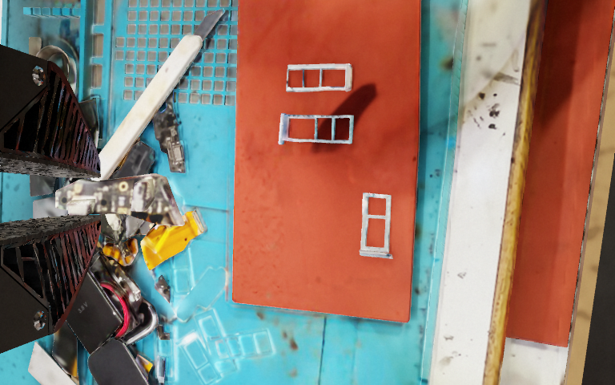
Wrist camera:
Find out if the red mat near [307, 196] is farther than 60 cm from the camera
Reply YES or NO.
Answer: NO
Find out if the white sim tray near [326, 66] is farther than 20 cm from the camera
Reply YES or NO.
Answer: YES
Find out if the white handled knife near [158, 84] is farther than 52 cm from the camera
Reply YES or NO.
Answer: NO
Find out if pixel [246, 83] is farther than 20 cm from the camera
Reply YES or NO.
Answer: YES
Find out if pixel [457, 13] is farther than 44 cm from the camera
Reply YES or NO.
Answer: NO
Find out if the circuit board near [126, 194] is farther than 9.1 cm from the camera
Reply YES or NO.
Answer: YES
